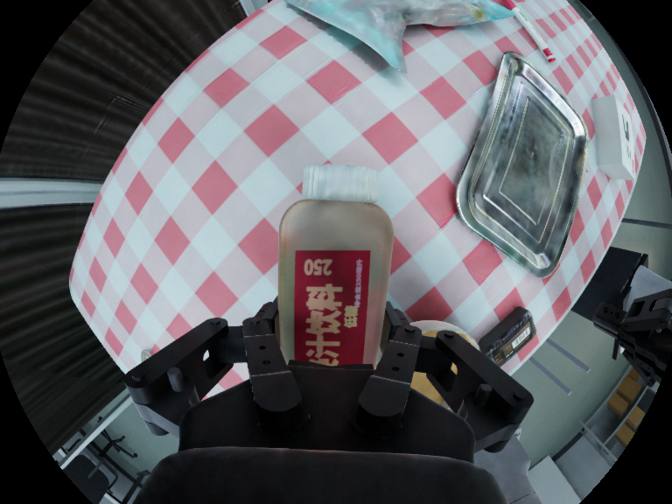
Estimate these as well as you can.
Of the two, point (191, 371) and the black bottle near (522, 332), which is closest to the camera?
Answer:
Point (191, 371)
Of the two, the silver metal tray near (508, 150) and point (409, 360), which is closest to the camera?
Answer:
Point (409, 360)
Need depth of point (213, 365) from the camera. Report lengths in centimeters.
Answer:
9.5 centimeters
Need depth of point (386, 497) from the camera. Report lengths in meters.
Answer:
0.015 meters
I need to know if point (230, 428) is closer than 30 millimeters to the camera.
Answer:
Nope
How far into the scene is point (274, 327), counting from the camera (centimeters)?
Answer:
11.3 centimeters
